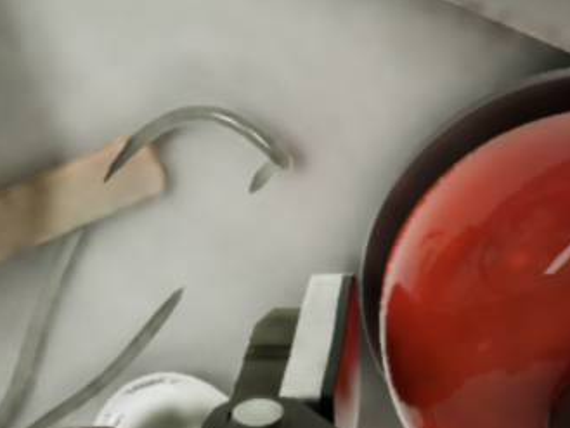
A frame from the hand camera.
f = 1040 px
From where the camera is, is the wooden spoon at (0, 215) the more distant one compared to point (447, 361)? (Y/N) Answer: Y
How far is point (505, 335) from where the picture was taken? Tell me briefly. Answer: Depth: 13.0 cm.
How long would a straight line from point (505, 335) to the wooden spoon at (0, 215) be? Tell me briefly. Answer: Somewhere around 7.8 cm.
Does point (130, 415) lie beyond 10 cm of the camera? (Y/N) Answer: Y
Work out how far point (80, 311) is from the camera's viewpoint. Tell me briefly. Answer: Maybe 17.3 cm.
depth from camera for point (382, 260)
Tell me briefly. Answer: Roughly 15.6 cm from the viewpoint.
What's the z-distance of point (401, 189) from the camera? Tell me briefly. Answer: Maybe 15.2 cm.
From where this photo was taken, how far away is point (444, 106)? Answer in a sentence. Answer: Its depth is about 15.2 cm.
